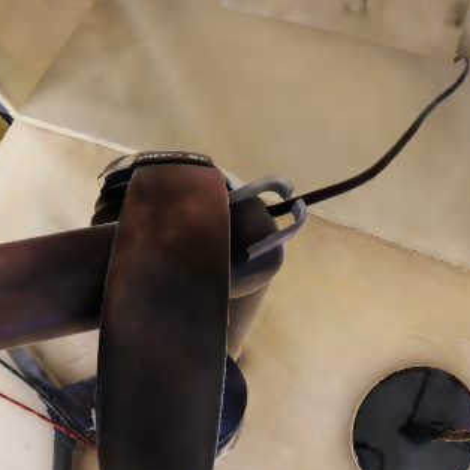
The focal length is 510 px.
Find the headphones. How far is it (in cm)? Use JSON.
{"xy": [151, 310], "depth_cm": 17.3}
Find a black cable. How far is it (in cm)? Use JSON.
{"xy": [322, 193], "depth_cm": 23.7}
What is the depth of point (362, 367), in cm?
43.3
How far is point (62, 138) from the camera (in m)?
0.618
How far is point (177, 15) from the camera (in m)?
0.631
